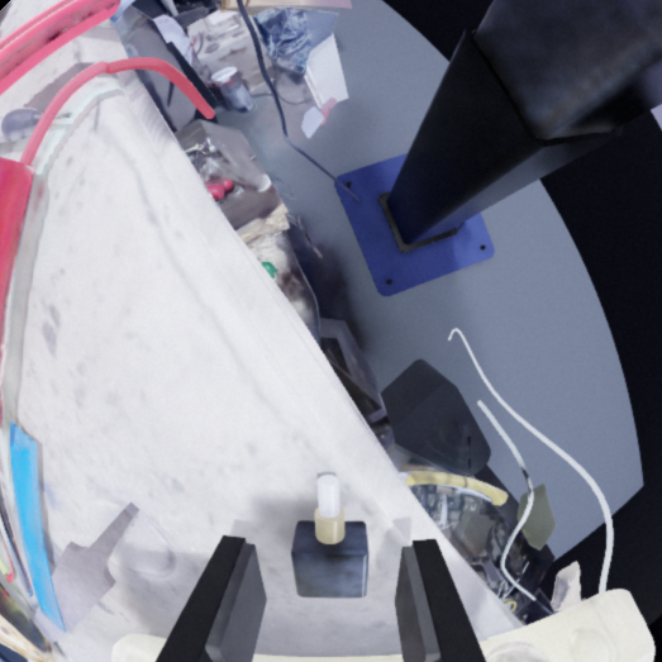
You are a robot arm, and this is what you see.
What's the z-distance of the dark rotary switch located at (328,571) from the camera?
7.6 cm
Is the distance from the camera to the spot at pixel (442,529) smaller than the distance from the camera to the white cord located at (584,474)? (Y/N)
N
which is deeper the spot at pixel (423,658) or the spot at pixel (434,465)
The spot at pixel (434,465)
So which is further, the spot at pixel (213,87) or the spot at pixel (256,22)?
The spot at pixel (213,87)
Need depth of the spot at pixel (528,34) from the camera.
16.7 cm
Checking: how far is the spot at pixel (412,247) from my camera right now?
98.3 cm
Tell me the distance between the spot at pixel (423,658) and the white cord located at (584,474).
36.3 cm
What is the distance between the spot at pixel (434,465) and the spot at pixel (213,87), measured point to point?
138.8 cm
